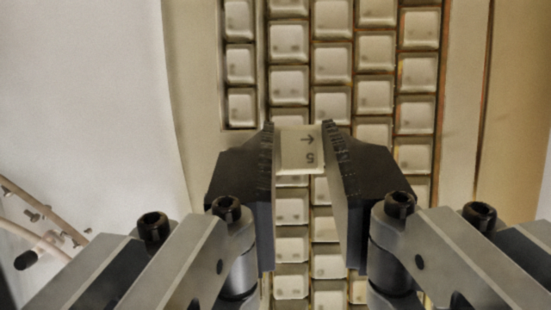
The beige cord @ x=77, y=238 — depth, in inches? about 7.7 inches
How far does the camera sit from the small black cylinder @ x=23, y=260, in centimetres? about 18.6 centimetres
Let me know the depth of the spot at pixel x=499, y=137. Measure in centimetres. about 18.7 centimetres
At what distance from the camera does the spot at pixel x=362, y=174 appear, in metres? about 0.091 metres
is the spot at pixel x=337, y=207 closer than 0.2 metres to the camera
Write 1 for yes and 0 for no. 1
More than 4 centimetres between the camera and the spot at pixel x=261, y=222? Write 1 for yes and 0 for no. 1
